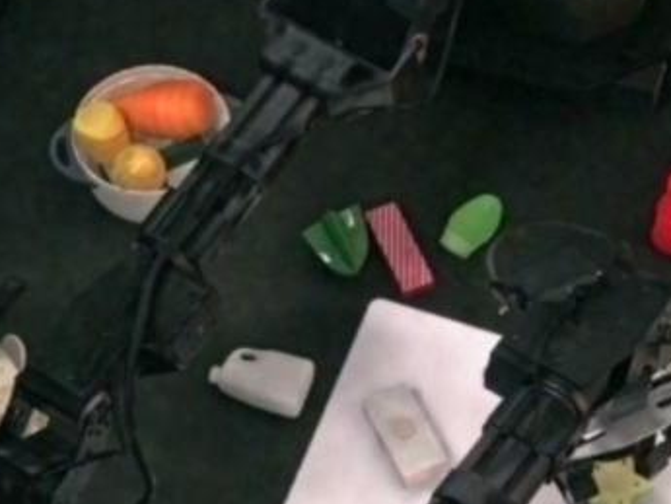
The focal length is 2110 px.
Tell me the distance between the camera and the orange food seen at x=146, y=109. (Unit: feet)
5.2
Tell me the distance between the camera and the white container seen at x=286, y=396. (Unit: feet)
4.8
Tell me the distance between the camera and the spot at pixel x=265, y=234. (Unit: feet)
5.2
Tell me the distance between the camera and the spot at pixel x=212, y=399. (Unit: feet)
4.9
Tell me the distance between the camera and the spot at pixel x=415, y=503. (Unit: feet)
4.8
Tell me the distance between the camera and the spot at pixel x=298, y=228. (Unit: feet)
5.2
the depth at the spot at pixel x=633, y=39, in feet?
5.3
